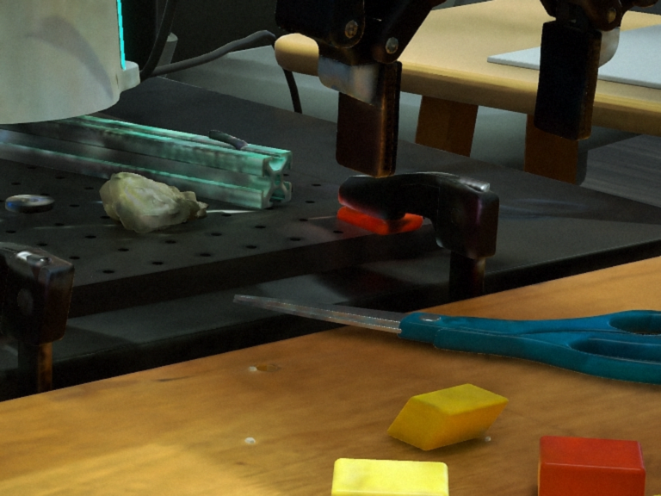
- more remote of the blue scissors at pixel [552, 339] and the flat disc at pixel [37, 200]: the flat disc
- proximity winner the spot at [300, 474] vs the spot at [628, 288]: the spot at [300, 474]
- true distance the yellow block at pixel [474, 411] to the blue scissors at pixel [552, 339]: 11.3 centimeters
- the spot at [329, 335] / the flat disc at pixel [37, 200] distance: 20.1 centimeters
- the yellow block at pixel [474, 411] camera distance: 72.9 centimeters
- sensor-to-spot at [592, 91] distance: 73.4 centimeters
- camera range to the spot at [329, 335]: 86.3 centimeters
